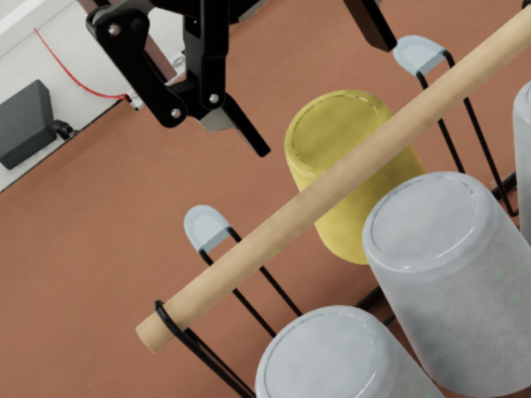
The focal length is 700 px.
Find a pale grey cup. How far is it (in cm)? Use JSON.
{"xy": [442, 242], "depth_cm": 28.0}
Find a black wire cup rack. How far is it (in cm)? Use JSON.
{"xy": [198, 299], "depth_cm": 30.6}
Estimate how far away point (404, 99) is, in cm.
59.4
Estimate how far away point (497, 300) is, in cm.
28.4
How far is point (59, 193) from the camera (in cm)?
76.3
